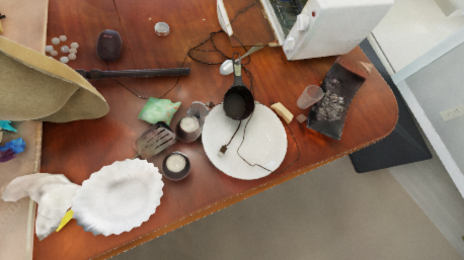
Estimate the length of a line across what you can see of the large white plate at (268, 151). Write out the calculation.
Real span ≈ 21.8 cm
Opposite edges: (202, 141), (286, 141)
Apparent span = 286 - 202 = 84 px
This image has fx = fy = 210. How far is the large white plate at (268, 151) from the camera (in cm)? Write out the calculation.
Depth = focal length × real span / apparent span = 210 × 21.8 / 84 = 54.5 cm
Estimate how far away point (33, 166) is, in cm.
47.1
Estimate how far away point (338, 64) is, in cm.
67.3
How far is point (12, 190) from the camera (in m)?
0.417
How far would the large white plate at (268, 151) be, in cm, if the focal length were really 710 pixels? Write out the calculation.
Depth = focal length × real span / apparent span = 710 × 21.8 / 84 = 184.3 cm
